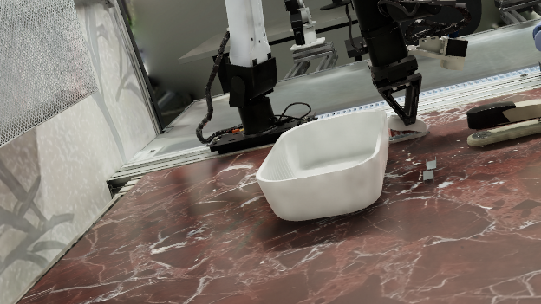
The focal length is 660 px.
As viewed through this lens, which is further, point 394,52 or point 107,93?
point 107,93

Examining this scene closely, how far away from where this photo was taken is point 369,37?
96.8 centimetres

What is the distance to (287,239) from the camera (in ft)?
2.623

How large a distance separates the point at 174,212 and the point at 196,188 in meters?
0.093

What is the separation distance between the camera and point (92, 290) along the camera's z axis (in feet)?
2.695

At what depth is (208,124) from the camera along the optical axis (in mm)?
1511

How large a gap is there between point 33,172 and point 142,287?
15.60 inches

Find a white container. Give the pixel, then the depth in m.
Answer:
(309, 161), 1.027 m

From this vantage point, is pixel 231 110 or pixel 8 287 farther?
pixel 231 110

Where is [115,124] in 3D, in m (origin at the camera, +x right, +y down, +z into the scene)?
(-0.321, -0.057, 1.381)

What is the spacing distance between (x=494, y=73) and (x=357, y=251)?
2.189 ft

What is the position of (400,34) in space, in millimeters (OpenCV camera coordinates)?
(191, -174, 968)

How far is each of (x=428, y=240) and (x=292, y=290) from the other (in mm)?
155

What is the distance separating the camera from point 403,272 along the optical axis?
2.121 feet

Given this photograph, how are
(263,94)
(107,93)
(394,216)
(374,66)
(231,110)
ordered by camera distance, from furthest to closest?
(231,110) → (107,93) → (263,94) → (374,66) → (394,216)

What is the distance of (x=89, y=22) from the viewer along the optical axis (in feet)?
4.488

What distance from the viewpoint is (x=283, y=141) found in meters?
0.985

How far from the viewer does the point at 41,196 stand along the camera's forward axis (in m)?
1.087
